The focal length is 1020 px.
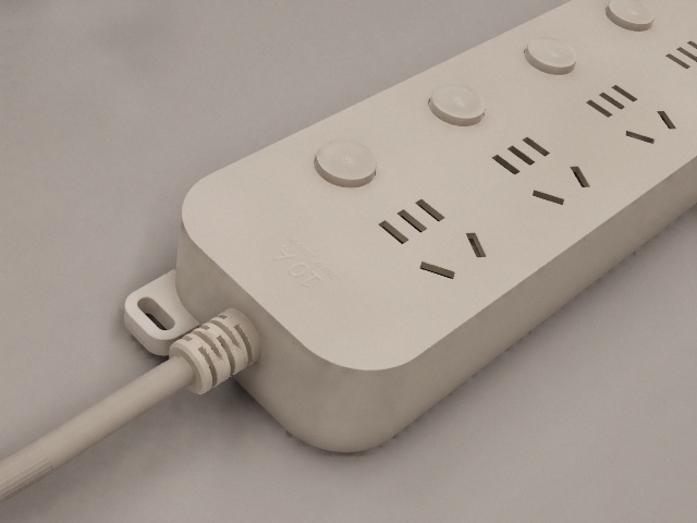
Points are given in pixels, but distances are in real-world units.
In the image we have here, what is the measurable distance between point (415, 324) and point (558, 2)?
0.206m

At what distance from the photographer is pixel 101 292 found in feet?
0.810

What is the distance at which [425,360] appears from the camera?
215 mm

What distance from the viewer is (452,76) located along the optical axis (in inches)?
11.03

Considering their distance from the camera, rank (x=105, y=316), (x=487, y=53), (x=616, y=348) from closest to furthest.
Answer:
1. (x=105, y=316)
2. (x=616, y=348)
3. (x=487, y=53)

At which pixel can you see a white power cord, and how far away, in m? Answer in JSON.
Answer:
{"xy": [12, 469], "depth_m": 0.190}

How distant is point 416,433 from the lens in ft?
0.767

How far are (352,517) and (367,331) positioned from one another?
40 mm

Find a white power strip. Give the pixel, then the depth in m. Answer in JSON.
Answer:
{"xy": [393, 276], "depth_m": 0.224}

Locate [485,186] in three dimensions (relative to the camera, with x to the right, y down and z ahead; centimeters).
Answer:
(3.4, -1.8, 25.0)

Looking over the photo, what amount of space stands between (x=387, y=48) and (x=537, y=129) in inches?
3.38

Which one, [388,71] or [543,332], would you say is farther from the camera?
[388,71]

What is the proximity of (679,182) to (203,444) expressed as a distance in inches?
5.80

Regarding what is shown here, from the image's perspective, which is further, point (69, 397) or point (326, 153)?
point (326, 153)

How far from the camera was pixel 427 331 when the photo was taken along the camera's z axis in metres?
0.215

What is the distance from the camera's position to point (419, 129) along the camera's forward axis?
26.2 cm

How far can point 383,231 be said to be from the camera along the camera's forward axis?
233 millimetres

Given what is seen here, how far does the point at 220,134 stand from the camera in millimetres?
294

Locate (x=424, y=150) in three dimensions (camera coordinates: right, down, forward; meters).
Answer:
(0.019, -0.028, 0.256)
